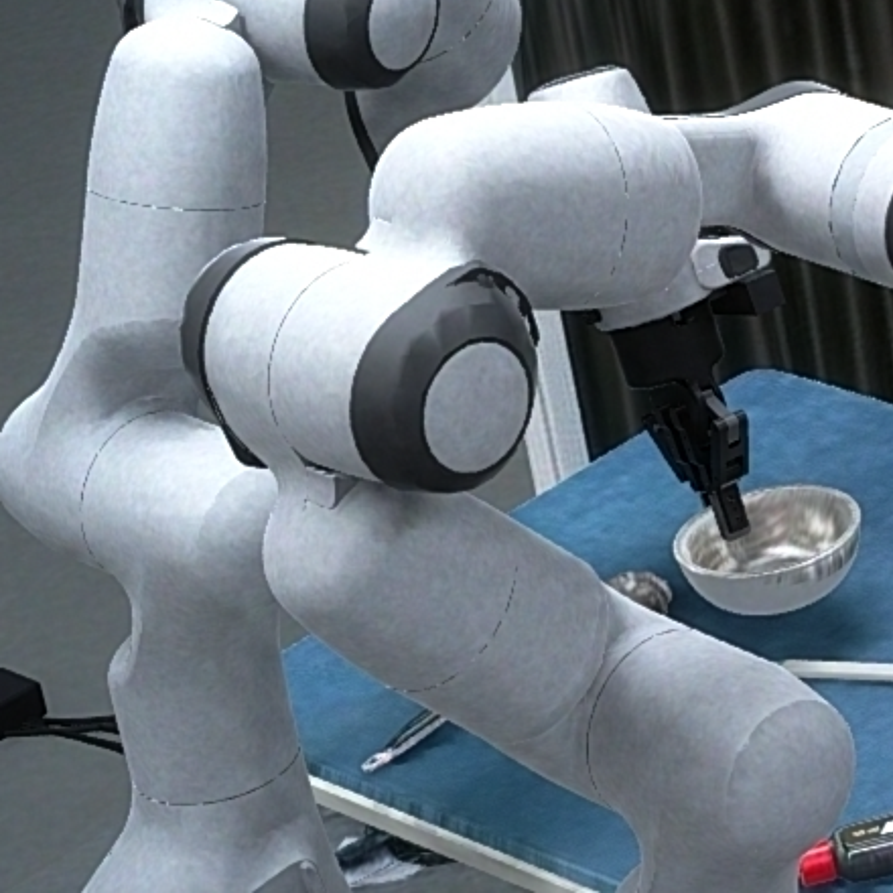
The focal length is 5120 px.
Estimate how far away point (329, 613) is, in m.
2.632
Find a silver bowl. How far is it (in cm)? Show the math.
Location: (825, 526)
Opposite edges: (673, 550), (855, 550)
Apparent size = 855 − 673 = 182 px
Actual size ≈ 13.0 cm
Depth = focal length × actual size ÷ apparent size = 5120 × 13.0 ÷ 182 = 365.7 cm
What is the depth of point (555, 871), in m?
3.429
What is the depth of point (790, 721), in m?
2.745
